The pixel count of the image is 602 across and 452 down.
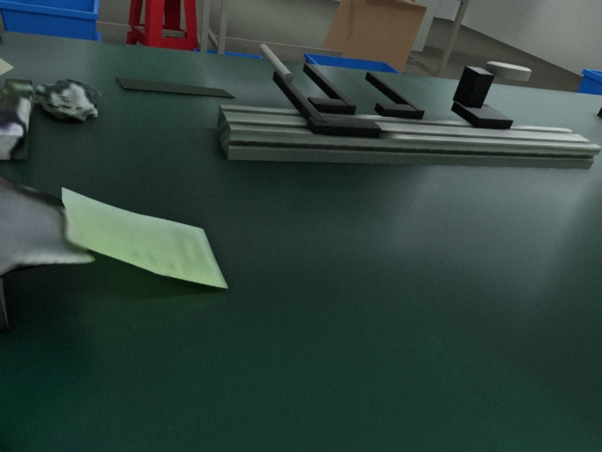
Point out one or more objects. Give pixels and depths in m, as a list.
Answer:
- grooved metal rail (316,136): 0.448 m
- flat dark strip (210,91): 0.570 m
- light green card (173,247): 0.287 m

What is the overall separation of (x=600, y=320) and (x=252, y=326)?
259mm

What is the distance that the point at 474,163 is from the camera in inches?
21.13

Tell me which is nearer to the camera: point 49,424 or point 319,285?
point 49,424

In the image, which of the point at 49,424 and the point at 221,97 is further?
the point at 221,97

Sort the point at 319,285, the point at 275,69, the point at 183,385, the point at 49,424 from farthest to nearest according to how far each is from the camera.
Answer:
the point at 275,69 > the point at 319,285 > the point at 183,385 > the point at 49,424

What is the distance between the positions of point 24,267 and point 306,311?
0.511 ft

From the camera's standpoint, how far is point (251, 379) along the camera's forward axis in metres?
0.24

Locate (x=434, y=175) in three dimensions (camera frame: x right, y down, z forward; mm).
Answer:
(145, -55, 497)

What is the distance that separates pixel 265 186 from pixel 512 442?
0.26 m

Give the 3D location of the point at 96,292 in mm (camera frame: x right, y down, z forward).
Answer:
(-119, 38, 266)

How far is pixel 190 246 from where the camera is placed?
300 mm

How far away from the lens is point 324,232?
363 millimetres

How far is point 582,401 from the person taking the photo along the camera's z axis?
26.9cm

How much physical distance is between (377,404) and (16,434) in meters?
0.17

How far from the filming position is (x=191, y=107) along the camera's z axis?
0.52 metres

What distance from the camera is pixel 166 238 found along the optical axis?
291 millimetres

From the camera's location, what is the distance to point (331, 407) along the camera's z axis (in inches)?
9.17
